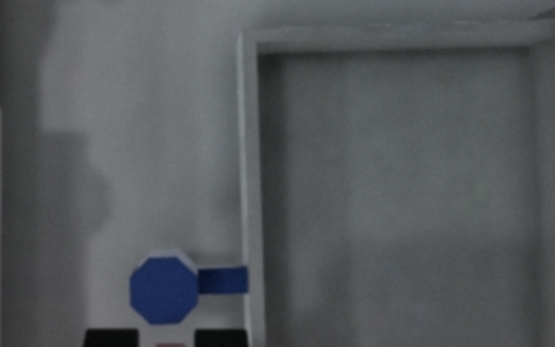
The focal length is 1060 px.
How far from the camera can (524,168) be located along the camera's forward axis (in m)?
0.254

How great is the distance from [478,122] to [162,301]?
0.089 m

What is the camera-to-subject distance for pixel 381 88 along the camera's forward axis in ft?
0.825

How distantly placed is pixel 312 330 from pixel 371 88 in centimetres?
5.9

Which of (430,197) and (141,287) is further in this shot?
(430,197)

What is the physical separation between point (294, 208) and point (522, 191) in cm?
5.4

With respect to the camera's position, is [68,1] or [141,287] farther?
[68,1]

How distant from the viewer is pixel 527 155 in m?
0.254

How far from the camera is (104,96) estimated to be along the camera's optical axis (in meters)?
0.254

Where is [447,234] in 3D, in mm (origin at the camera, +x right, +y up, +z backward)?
(40, -14, -253)

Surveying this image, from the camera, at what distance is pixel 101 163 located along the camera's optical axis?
0.834 ft

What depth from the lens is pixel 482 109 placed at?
0.254m

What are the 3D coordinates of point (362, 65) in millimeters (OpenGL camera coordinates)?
(20, 25, -251)

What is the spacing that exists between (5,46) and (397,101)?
3.76 inches

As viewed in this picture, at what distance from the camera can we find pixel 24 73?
0.253 m

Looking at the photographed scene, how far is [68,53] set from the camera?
0.253 metres

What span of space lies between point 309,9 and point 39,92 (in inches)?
2.72

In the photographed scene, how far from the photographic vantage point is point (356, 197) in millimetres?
251

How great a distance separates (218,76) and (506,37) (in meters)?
0.068

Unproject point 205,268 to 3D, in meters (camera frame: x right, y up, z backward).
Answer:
(-0.016, -0.021, -0.231)
